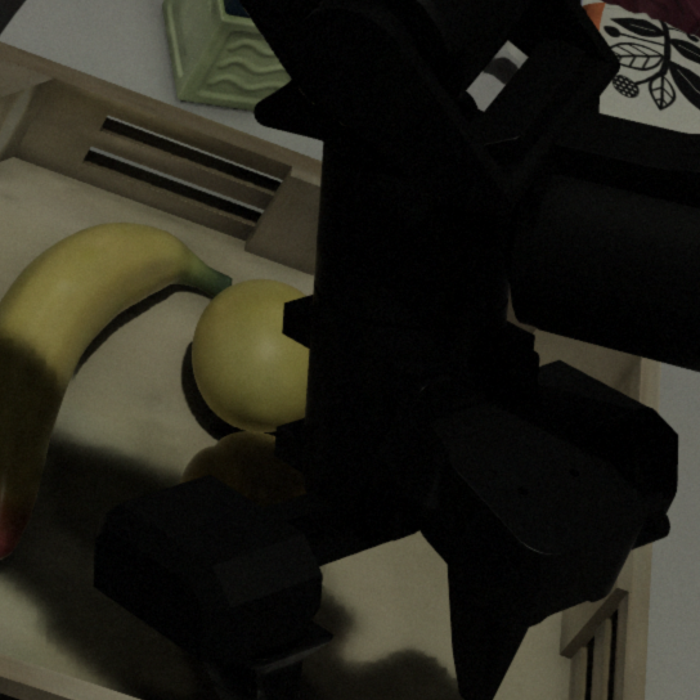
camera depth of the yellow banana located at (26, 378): 118 centimetres
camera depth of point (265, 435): 119 centimetres
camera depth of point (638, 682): 120 centimetres
